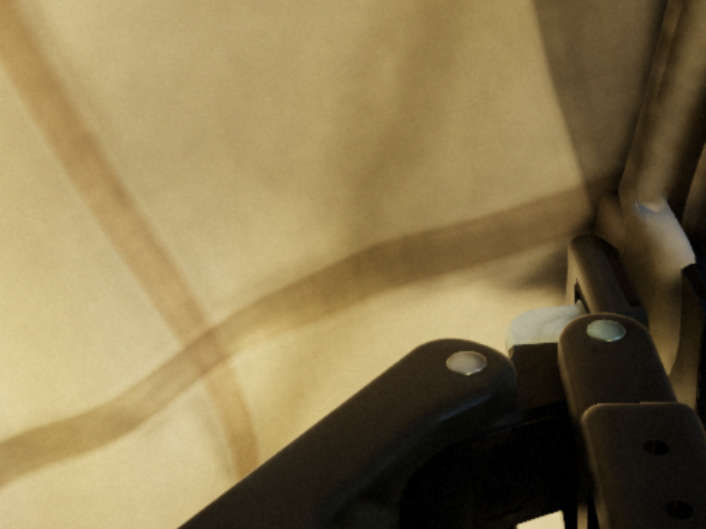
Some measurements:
Tell me the distance from the viewpoint to point (541, 188).
14.9 cm
What's the distance from my viewpoint to point (21, 27)?
13.9 cm
Tell me: point (237, 463) or point (292, 57), which is nearer the camera?
Point (292, 57)
What distance is point (434, 502) from the camera at?
12.2 cm
10 cm: is point (209, 394) farther than that from the camera?
Yes
